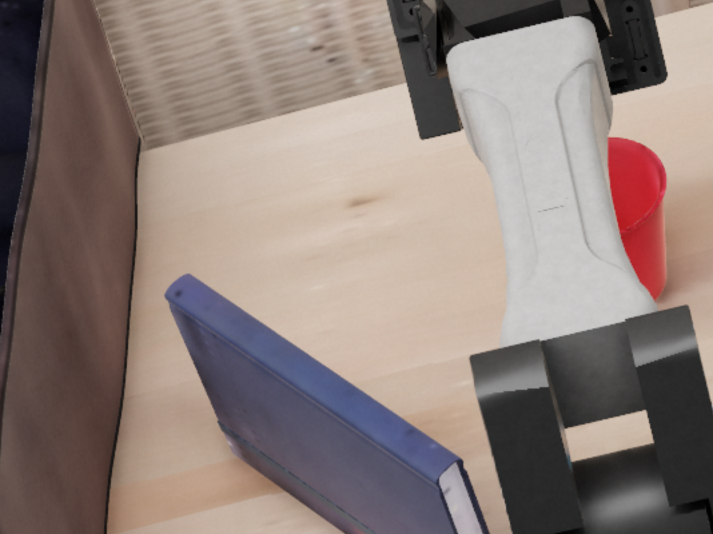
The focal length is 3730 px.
1. What is the depth value of the blue book near (295, 449)? No need to be exact.
approximately 2.0 m
2. camera to the spot at pixel (122, 405) longer than camera to the spot at pixel (526, 116)? Reply YES or NO.
YES
3. From the camera's point of view, which is nearer: the spot at pixel (234, 214) or the spot at pixel (343, 423)?
the spot at pixel (343, 423)
4. What's the camera's distance to the spot at pixel (315, 200)? No need to be exact.
approximately 2.2 m
5. distance camera the spot at pixel (594, 83)
No need to be exact.
approximately 1.6 m
6. From the camera, how far is the spot at pixel (194, 250)? No need to be exact.
approximately 2.2 m
